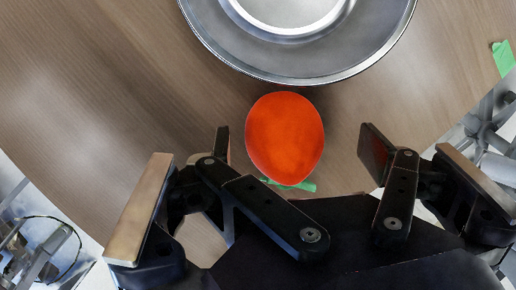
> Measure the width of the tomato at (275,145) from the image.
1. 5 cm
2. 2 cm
1.
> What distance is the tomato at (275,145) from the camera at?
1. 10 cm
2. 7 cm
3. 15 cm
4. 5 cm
3.
